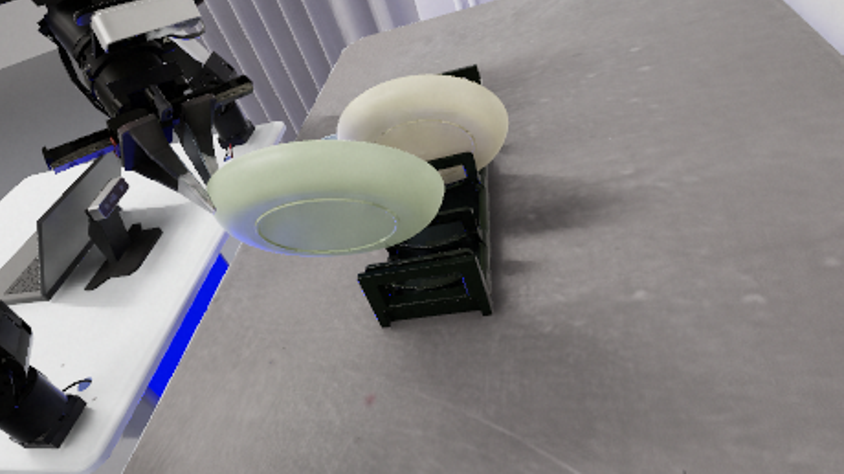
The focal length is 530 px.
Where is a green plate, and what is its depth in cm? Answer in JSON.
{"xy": [287, 180], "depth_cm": 35.7}
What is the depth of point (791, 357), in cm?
38.5
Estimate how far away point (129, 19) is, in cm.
34.7
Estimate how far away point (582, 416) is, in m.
0.405
